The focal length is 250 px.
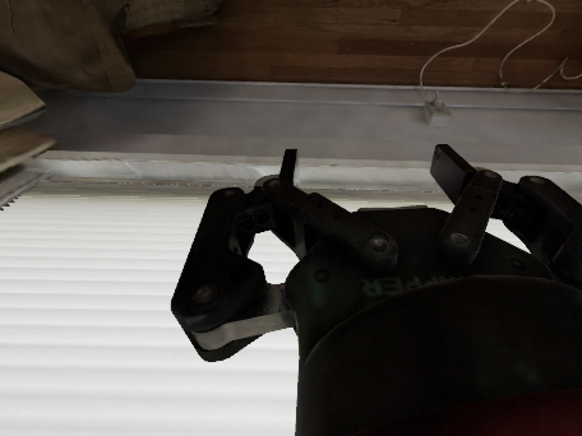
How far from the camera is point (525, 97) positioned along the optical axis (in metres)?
0.796

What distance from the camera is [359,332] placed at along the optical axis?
0.046 m

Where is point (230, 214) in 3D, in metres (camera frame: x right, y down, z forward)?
(-0.020, -0.003, 0.102)

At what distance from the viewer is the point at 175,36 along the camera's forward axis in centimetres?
102.6

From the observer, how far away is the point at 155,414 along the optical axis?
0.276 meters

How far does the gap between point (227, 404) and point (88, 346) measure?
154 millimetres

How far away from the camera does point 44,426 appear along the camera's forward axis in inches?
10.75

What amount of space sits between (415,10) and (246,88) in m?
0.723

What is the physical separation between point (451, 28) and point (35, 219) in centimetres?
124.2

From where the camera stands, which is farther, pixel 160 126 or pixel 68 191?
pixel 160 126

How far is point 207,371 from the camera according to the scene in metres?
0.273

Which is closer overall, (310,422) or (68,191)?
(310,422)

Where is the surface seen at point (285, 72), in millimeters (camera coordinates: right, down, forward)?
(-1, -641, 1026)

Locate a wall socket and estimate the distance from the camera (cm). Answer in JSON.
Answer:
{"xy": [429, 112], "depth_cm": 73.8}

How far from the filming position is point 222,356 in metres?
0.088

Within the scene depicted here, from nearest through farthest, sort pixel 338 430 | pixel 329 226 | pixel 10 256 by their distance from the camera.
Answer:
pixel 338 430 → pixel 329 226 → pixel 10 256

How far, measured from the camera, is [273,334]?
0.286m

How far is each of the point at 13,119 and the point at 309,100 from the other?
0.756 meters
